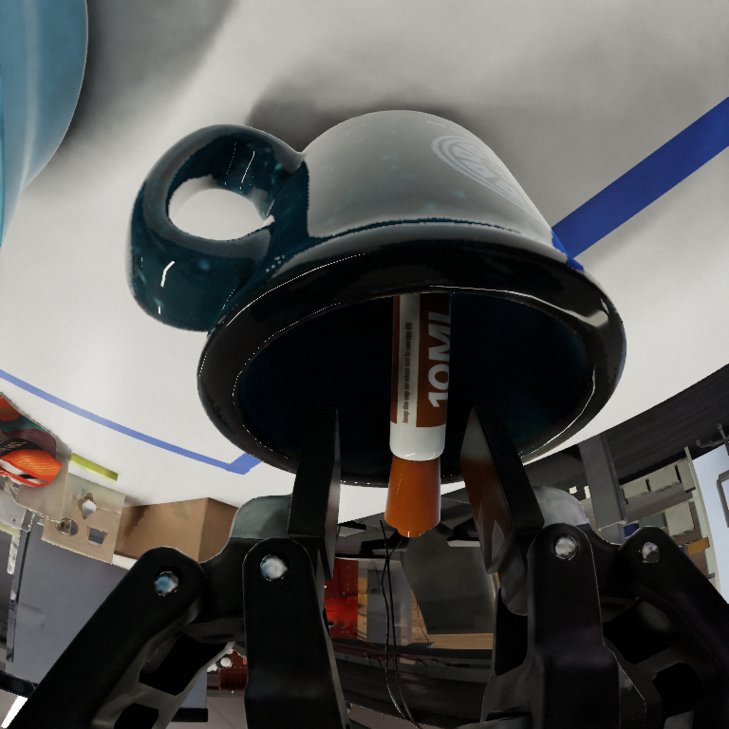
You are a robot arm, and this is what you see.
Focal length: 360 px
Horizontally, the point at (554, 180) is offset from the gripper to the right.
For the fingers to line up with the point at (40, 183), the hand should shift 16.4 cm to the left.
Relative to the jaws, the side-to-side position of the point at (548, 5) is 4.9 cm to the right.
